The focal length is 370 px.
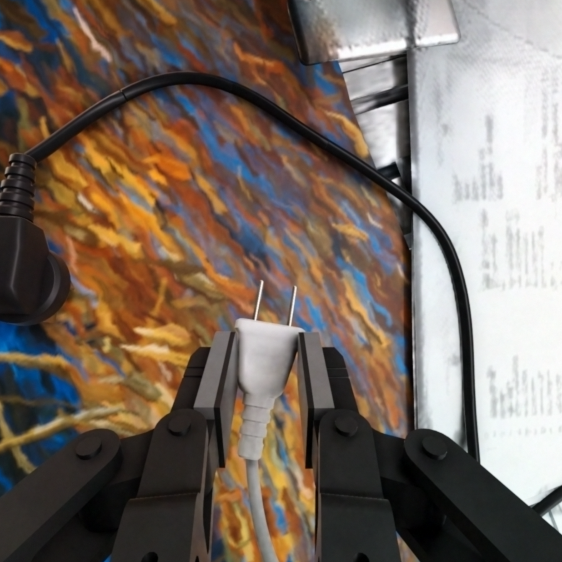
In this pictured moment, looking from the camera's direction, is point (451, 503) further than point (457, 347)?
No

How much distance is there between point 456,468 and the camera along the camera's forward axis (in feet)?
0.25

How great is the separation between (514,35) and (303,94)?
0.13 meters

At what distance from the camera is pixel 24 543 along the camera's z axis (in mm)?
63

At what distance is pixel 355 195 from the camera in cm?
19.9

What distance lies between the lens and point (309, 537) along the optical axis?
0.19 meters

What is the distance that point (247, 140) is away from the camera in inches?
7.41

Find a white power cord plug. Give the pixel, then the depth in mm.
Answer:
[263, 343], 126 mm

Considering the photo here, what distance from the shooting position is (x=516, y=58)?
0.21 meters

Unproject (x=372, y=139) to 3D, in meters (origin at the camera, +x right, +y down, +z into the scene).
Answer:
(0.051, -0.078, 0.203)

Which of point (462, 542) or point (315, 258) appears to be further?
point (315, 258)

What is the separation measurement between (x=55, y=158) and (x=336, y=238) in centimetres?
14.2

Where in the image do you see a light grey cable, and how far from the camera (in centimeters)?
[271,555], 11.1 centimeters

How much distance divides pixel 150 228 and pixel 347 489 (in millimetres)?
147

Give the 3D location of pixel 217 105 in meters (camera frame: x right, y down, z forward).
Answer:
(-0.032, -0.089, 0.185)

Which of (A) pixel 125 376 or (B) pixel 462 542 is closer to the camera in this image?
(B) pixel 462 542

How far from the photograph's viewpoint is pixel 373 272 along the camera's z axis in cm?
20.0

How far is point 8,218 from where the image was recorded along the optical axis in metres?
0.13

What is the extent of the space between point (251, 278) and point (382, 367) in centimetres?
8.6

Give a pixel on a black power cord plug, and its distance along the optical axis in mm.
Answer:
(12,292), 126 mm
